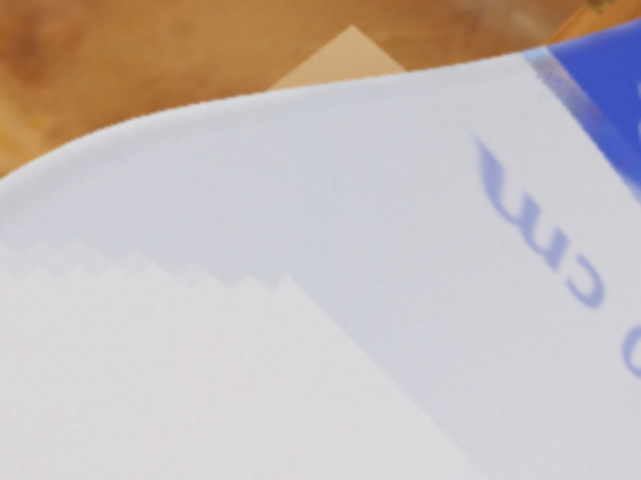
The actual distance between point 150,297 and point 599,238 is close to 13.3 cm.
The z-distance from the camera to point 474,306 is 119.2 cm.
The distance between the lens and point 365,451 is 115.7 cm.
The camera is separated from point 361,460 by 115.5 cm.
